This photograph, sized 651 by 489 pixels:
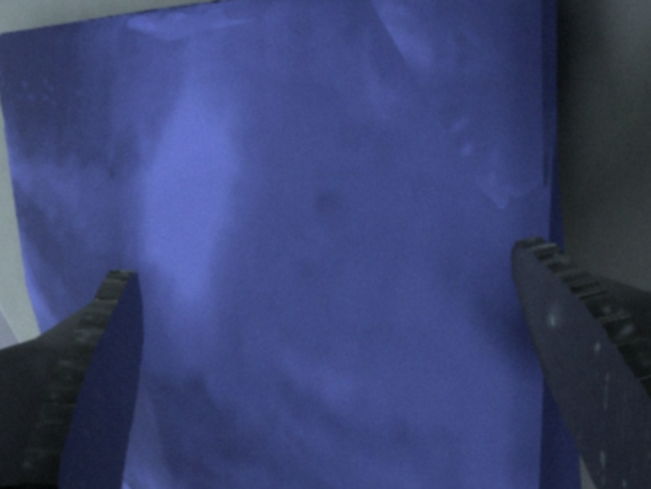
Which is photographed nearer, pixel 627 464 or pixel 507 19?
pixel 627 464

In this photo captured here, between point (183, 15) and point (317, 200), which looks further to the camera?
point (183, 15)

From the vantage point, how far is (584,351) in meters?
0.103

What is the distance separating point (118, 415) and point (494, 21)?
99 millimetres

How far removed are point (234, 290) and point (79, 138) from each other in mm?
100

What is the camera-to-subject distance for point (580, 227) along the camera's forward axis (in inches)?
8.29

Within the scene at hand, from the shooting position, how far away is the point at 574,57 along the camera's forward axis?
18.2cm

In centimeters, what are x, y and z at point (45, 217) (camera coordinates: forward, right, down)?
(34.9, -10.8, -1.1)

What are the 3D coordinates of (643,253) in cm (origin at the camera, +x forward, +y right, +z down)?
(24.1, 7.9, 0.2)

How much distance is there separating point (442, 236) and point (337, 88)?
4.2cm

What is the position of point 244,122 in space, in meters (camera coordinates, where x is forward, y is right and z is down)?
(0.227, -0.020, -0.030)

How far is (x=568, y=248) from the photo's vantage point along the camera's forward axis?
0.214 m

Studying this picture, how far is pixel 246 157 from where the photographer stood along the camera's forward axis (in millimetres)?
229

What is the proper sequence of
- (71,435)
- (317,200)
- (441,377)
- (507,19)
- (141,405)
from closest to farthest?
(71,435), (507,19), (441,377), (317,200), (141,405)

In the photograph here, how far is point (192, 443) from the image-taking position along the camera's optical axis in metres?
0.275

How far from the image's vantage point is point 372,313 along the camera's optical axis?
20.2cm

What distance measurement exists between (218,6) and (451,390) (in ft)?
0.372

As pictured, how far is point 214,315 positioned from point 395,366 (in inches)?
2.66

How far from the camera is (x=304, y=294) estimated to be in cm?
21.9

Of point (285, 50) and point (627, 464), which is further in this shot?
point (285, 50)

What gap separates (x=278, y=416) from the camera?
233 millimetres

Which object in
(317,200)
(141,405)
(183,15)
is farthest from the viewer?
(141,405)
